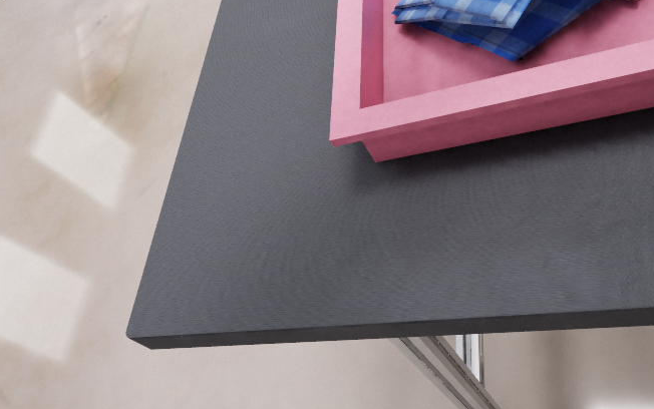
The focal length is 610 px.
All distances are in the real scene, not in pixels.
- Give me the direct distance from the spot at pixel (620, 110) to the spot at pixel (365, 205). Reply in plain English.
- Roughly 18.2 cm in a straight line.
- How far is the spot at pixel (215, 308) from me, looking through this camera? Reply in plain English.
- Roughly 45.9 cm from the viewpoint.
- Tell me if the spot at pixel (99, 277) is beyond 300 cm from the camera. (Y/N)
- N
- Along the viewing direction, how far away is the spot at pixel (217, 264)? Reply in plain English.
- The camera is 47.9 cm from the spot at pixel (217, 264).
